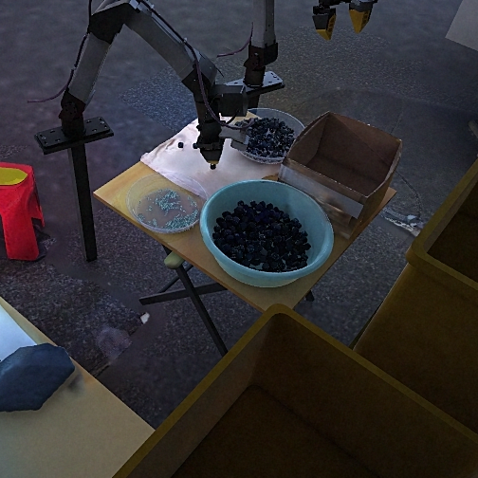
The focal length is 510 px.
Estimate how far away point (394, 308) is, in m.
1.072
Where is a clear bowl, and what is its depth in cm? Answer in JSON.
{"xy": [186, 186], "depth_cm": 136.6}
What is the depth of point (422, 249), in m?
0.951
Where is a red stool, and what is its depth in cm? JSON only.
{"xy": [16, 196], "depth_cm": 171.4}
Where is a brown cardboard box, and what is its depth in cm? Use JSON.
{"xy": [336, 177], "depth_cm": 145.5}
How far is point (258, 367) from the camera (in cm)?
121.8
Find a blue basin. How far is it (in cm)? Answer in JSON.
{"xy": [321, 222], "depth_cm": 123.3}
